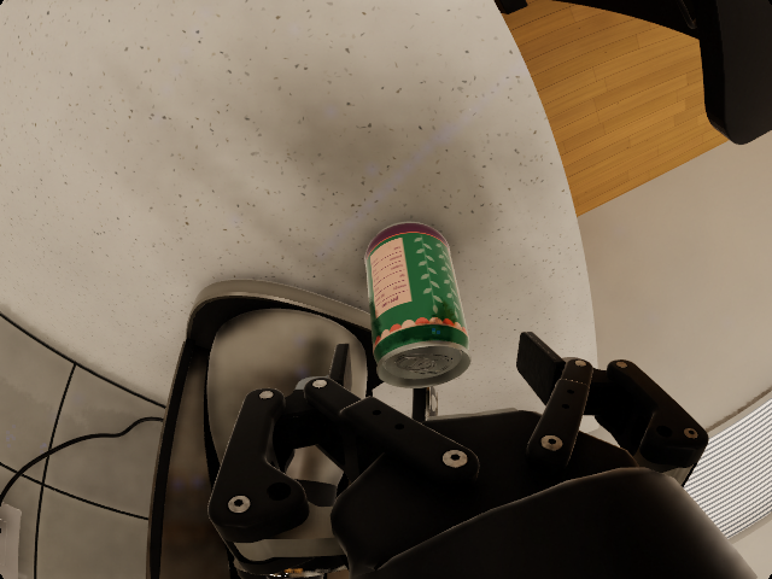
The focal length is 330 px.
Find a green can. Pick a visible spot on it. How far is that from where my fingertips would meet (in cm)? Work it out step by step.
Where the fingertips would meet: at (433, 344), depth ≈ 17.1 cm
Green can: at (407, 309), depth ≈ 16.4 cm
Forward = object depth - fingertip depth = 16.4 - 17.1 = -0.7 cm
Right of the fingertips ≈ -1.5 cm
Down from the fingertips ≈ -1.9 cm
Total distance = sqrt(forward^2 + right^2 + down^2) = sqrt((-0.7)^2 + (-1.5)^2 + (-1.9)^2) = 2.5 cm
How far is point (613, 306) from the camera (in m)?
1.052
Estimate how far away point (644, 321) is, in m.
0.946
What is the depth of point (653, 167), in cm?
110.7
